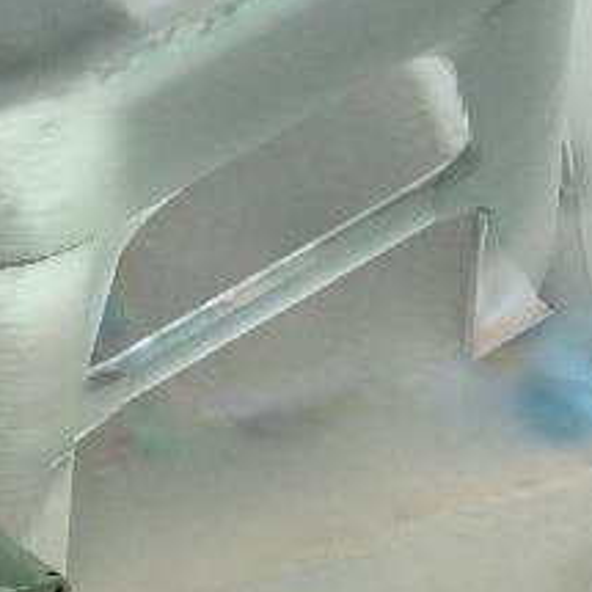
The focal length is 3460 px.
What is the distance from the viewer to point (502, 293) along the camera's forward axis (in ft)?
4.997

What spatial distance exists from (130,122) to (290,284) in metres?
0.245

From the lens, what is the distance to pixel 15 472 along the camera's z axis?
135.7 cm

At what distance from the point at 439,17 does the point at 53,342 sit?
186mm

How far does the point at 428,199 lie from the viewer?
4.443ft

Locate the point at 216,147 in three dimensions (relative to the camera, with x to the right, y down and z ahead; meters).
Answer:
(-0.027, -0.050, 1.173)

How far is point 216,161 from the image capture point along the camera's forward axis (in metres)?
1.184

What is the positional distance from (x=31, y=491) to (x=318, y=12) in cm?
33.1

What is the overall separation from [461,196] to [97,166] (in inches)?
10.88

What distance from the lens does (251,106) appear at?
3.805 ft

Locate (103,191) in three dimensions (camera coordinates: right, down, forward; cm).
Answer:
(-6.4, -3.5, 114.8)

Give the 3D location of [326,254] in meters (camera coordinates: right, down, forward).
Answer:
(0.012, -0.016, 1.342)

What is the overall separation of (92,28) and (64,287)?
0.513 feet

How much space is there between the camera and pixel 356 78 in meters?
1.194

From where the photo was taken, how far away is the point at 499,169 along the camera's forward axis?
1.374 m

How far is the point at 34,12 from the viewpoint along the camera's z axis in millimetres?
1072

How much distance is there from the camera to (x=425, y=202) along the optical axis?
135.5 centimetres

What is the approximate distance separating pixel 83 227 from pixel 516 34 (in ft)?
0.615
